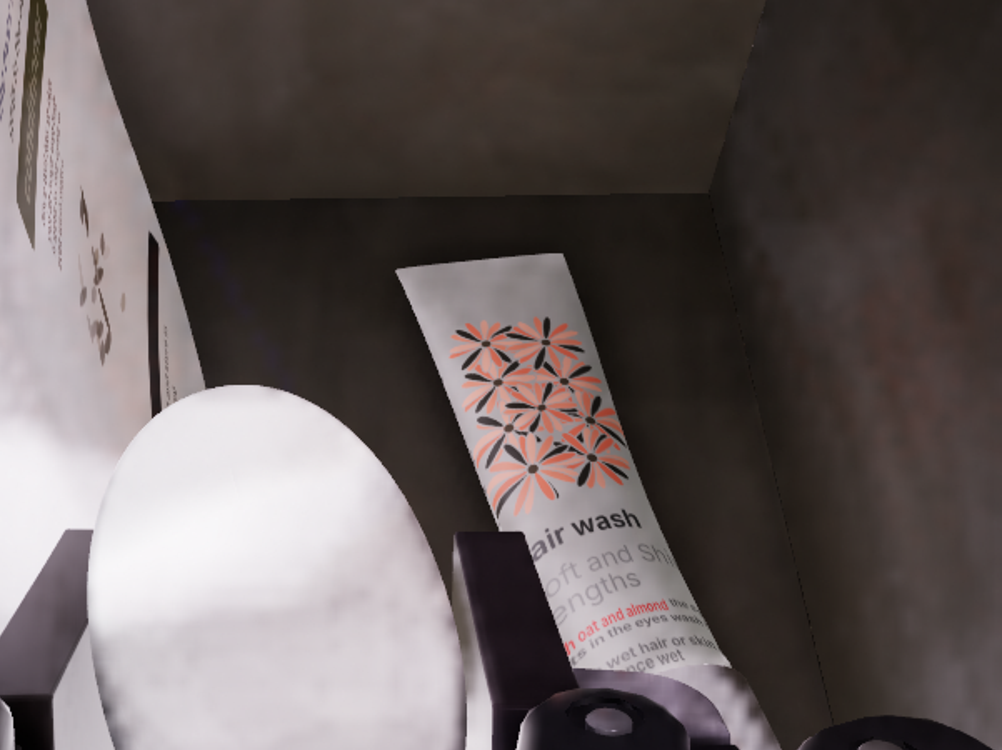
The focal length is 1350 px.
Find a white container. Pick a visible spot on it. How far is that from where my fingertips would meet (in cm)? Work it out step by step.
Where the fingertips would meet: pixel (297, 612), depth ≈ 14.4 cm
White container: pixel (285, 694), depth ≈ 10.8 cm
Forward = object depth - fingertip depth = 10.8 - 14.4 = -3.6 cm
Right of the fingertips ≈ 0.1 cm
Down from the fingertips ≈ -0.1 cm
Distance = √(forward² + right² + down²) = √((-3.6)² + 0.1² + (-0.1)²) = 3.6 cm
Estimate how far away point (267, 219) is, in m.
0.306
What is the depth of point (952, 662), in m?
0.188
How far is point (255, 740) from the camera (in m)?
0.105
